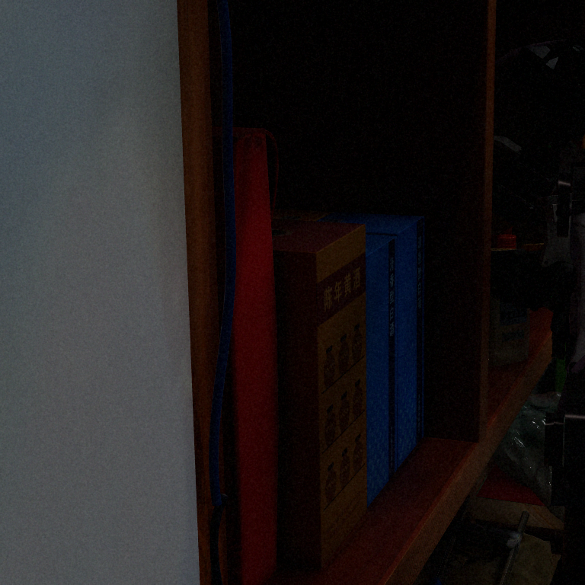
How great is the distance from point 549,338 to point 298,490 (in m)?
0.740

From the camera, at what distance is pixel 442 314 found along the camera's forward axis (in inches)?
49.23

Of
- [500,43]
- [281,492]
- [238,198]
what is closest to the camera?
[238,198]

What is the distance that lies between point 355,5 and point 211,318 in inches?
25.80

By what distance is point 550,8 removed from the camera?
1782 mm

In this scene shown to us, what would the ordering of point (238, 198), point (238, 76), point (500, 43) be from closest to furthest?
1. point (238, 198)
2. point (238, 76)
3. point (500, 43)

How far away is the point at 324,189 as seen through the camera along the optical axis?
49.79 inches

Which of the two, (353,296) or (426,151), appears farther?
(426,151)

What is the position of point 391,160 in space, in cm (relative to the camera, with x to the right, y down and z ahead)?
(9.8, -13.1, 123.2)

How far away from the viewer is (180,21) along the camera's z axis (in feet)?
1.891

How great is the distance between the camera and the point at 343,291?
100.4cm

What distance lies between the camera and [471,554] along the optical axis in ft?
5.285

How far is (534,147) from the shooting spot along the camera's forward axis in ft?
5.070

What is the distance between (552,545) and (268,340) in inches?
56.91

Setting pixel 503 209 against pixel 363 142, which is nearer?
pixel 363 142

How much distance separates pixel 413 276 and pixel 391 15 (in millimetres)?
253

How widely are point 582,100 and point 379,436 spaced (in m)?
0.591

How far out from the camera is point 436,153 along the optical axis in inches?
47.80

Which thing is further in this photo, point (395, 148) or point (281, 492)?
point (395, 148)

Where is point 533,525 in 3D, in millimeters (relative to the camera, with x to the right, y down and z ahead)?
(454, 438, 2342)

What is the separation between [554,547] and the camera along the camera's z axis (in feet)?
7.337

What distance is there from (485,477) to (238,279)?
177.0 centimetres

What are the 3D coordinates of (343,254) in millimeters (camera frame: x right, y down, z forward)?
(41, -31, 998)
